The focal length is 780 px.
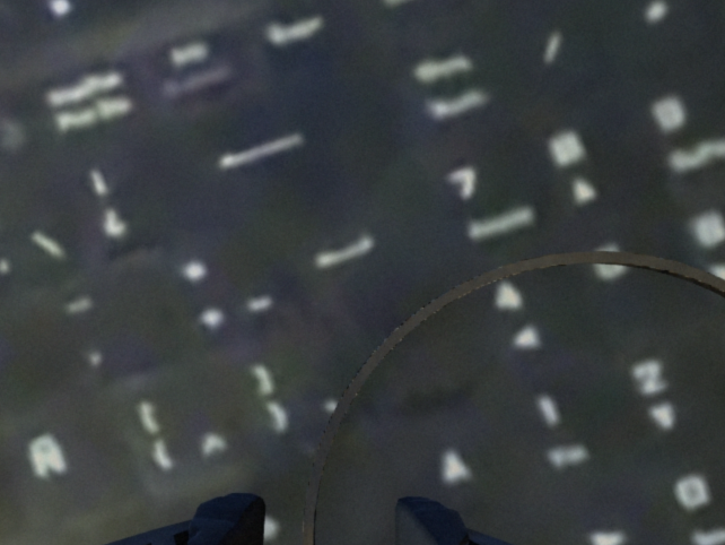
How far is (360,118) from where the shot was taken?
121 millimetres

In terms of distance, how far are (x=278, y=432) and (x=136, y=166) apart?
4.6 centimetres

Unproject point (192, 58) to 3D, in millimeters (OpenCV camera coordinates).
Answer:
(-26, -33, 122)

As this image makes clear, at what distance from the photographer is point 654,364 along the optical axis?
0.388 ft

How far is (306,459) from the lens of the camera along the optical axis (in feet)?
0.38

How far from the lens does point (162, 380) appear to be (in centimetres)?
11.8

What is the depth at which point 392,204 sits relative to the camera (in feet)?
0.39

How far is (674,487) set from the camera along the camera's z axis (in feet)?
0.38

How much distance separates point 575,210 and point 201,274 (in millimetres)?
58

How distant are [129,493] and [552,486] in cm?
6.5

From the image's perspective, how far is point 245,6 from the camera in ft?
0.40

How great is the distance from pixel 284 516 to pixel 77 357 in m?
0.04

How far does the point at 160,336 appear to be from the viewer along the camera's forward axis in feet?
0.39

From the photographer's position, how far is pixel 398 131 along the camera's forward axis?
0.12 metres

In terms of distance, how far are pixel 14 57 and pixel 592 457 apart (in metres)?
0.11

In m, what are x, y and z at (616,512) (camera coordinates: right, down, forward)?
(0.039, 0.037, 0.117)

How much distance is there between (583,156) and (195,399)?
0.07 metres

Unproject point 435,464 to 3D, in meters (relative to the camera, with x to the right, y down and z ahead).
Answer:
(0.011, 0.029, 0.117)
